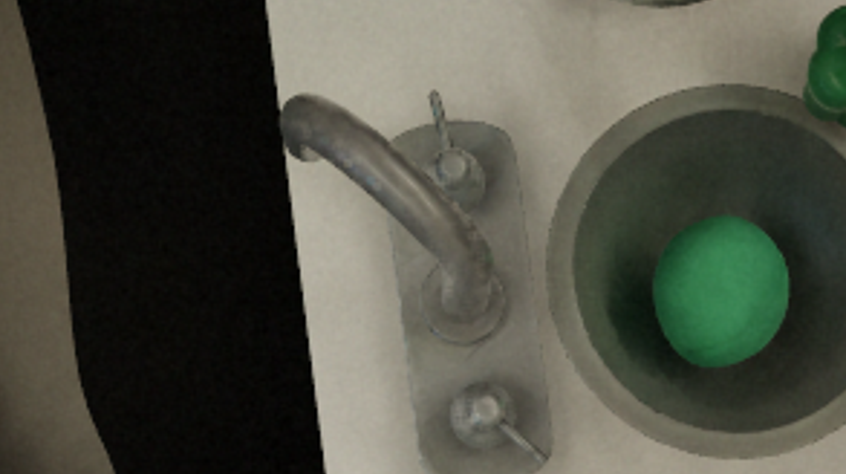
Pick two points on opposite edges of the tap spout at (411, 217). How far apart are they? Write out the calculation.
True size ≈ 10.5 cm
Edges: (292, 95), (487, 295)
Size in pixels = √((487 - 292)² + (295 - 95)²) = 279 px
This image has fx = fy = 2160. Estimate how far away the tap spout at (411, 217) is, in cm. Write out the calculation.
Depth = focal length · true size / size in pixels = 2160 · 10.5 / 279 = 81.3 cm
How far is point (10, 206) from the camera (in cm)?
177.9
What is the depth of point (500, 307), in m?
0.913
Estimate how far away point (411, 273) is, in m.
0.917
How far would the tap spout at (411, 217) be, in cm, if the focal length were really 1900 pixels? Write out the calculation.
Depth = focal length · true size / size in pixels = 1900 · 10.5 / 279 = 71.5 cm
